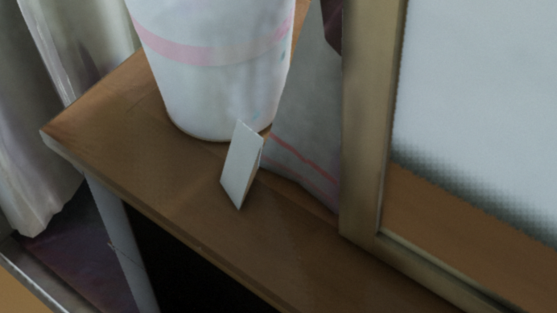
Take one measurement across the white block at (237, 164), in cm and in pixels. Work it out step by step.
Actual span ≈ 3.8 cm
Opposite edges: (225, 161), (257, 170)
Span in pixels = √((257 - 225)² + (170 - 161)²) = 33 px
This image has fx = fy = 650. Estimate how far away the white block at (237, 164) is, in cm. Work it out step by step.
Depth = focal length × actual span / span in pixels = 650 × 3.8 / 33 = 74.8 cm
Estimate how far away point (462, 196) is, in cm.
52.8
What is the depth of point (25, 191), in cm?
152.4
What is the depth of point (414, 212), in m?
0.593
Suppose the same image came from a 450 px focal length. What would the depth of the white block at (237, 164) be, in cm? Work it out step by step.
Depth = focal length × actual span / span in pixels = 450 × 3.8 / 33 = 51.8 cm
